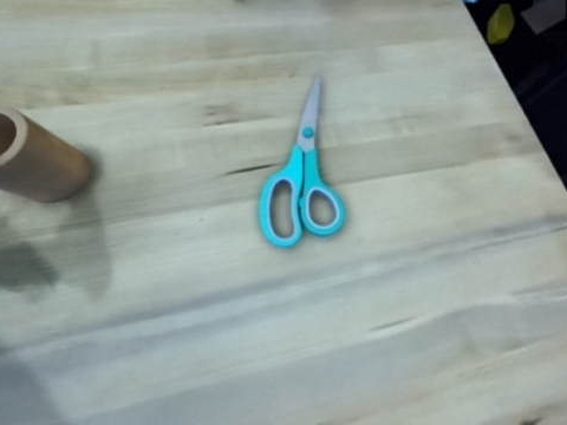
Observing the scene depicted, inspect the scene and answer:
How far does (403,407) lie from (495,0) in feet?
4.740

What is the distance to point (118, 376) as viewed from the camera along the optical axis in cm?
19.9

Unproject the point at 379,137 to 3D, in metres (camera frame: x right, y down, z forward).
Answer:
(0.112, -0.085, 0.250)

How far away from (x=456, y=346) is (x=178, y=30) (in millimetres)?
451

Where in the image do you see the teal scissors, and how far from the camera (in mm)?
(305, 146), 242 mm

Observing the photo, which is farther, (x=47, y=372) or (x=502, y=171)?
(x=502, y=171)

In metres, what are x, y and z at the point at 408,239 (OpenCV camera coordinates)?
(0.126, 0.026, 0.215)

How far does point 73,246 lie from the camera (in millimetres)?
232

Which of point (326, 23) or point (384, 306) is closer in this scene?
point (384, 306)

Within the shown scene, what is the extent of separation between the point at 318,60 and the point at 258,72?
2.97 inches

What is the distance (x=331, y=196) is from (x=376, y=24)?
264 mm

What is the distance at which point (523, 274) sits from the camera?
7.80 inches

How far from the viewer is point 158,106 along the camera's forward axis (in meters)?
0.273

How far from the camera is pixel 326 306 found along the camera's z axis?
20.3cm

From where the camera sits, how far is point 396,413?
176 mm

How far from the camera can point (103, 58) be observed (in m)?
0.295

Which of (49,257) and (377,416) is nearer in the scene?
(377,416)

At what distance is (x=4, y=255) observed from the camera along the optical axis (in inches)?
9.16
